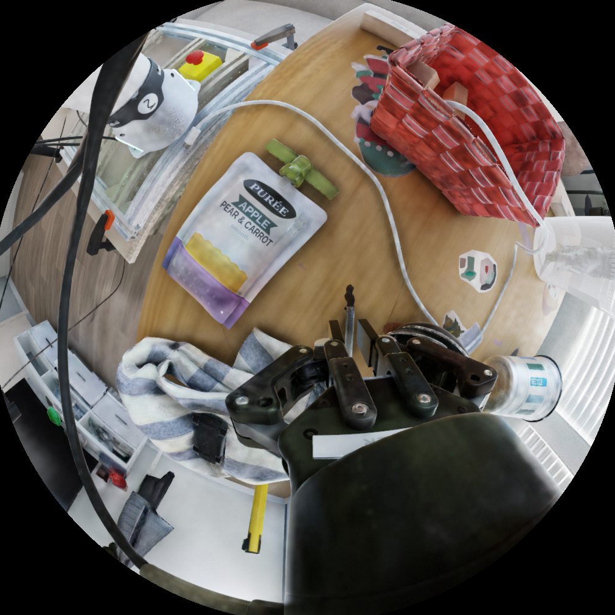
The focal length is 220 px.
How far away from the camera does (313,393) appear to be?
0.621 ft

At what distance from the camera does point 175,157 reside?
282 millimetres

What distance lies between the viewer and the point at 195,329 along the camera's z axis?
0.180 meters

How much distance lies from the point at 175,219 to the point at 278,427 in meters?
0.172

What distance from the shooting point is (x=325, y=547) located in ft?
0.069

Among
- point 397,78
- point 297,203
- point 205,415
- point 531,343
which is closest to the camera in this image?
point 397,78

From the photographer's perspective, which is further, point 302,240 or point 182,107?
point 182,107

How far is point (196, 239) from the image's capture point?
5.22 inches

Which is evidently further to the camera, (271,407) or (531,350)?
(531,350)

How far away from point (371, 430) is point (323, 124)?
198 millimetres

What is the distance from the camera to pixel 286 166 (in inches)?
4.99

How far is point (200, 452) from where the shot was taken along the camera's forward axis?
0.164 metres

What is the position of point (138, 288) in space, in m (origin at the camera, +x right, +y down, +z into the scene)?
(-1.068, -0.117, 1.090)

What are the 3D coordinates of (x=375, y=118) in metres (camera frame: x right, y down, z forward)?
(0.048, -0.133, 0.108)

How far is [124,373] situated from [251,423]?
14.6 centimetres

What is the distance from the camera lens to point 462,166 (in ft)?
0.295

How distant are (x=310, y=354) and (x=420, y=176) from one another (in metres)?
0.166

